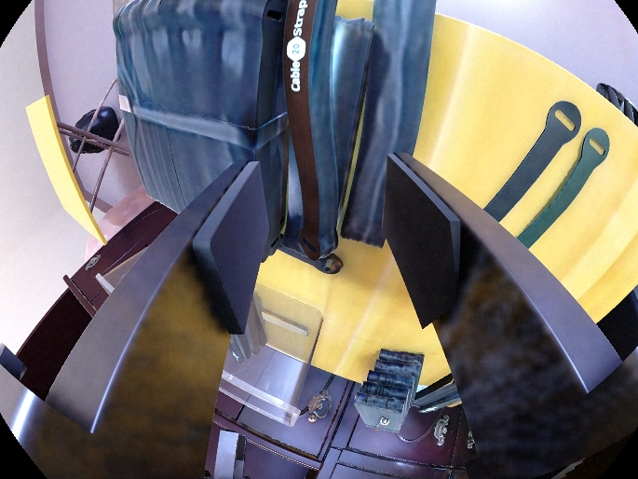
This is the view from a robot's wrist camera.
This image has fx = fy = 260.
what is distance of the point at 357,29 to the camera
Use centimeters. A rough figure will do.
10

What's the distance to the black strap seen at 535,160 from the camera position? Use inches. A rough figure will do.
5

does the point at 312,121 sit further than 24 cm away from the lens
No.

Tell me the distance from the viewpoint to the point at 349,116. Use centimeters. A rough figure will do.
14

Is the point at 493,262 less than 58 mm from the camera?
Yes.

